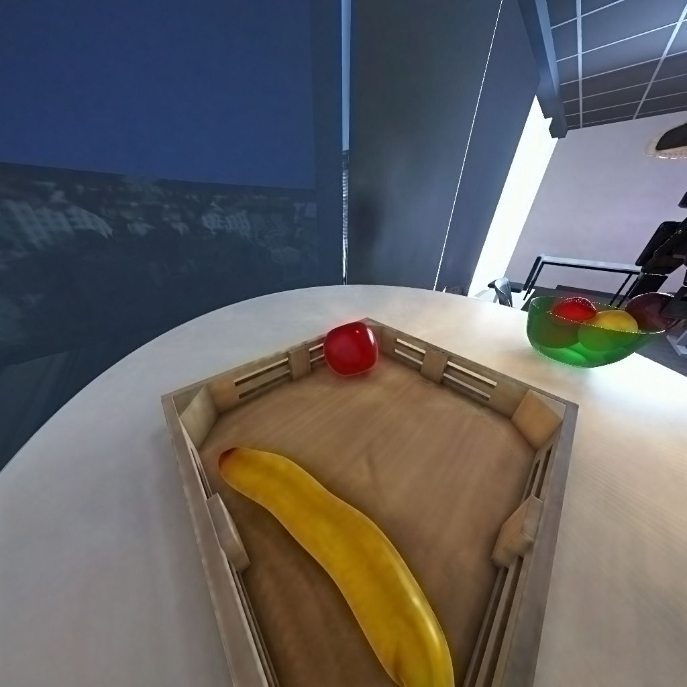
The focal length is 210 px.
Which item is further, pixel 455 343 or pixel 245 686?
pixel 455 343

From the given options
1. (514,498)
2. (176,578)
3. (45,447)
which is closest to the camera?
(176,578)

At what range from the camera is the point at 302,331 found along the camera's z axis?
1.469ft

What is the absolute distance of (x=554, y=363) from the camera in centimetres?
36.8

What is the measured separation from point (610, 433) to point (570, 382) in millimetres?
97

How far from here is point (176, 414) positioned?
0.189m

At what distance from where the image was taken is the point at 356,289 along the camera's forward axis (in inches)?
28.40

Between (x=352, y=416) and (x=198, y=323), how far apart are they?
416mm

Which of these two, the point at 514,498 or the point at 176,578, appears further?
the point at 514,498

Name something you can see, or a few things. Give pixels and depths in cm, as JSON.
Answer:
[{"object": "green bowl", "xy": [598, 351], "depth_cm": 31.2}, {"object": "small red fruit toy", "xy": [577, 313], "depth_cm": 31.2}, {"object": "yellow banana toy", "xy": [411, 646], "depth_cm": 9.1}, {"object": "large red fruit toy", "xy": [355, 358], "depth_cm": 27.5}]

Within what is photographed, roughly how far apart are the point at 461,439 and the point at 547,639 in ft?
0.416

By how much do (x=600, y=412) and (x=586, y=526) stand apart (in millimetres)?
180

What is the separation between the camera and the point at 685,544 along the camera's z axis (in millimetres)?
162

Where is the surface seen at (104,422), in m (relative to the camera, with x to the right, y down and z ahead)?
(-0.275, 0.091, 0.245)

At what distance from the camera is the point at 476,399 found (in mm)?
277

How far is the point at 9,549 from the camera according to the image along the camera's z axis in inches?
5.96

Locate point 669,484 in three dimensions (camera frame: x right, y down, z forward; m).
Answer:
(0.306, 0.132, 0.200)

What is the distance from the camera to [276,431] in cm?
23.3
